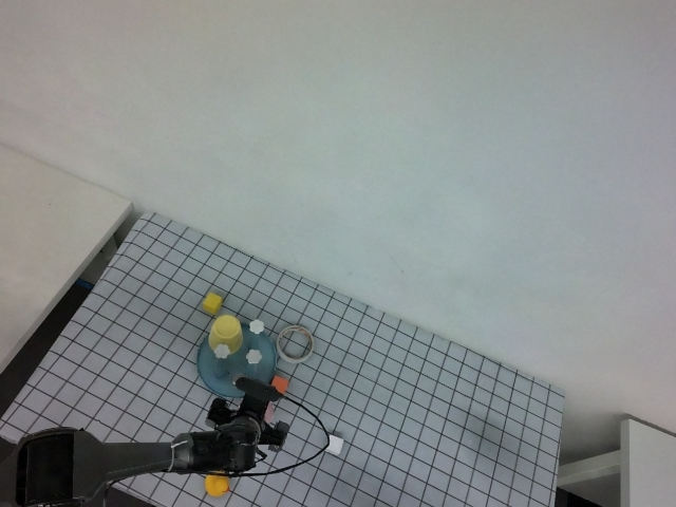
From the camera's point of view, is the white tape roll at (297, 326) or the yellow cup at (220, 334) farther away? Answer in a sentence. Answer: For the yellow cup at (220, 334) versus the white tape roll at (297, 326), the deeper object is the white tape roll.
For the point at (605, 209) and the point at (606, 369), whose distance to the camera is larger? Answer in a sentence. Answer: Between the point at (605, 209) and the point at (606, 369), the object deeper in the scene is the point at (606, 369).
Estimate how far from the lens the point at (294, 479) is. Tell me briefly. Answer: The point at (294, 479) is at a depth of 107.0 centimeters.
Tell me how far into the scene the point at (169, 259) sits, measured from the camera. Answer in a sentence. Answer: From the viewpoint of this photo, the point at (169, 259) is 127.2 centimeters away.
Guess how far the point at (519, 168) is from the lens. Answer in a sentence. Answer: Relative to the camera, the point at (519, 168) sits at a depth of 81.7 centimeters.
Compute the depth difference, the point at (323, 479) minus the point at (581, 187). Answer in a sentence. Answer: The depth gap between the point at (581, 187) and the farther point at (323, 479) is 27.8 centimeters.
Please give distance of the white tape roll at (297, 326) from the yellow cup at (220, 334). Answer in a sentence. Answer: A string stretched from the white tape roll at (297, 326) to the yellow cup at (220, 334) would measure 23.0 centimeters.
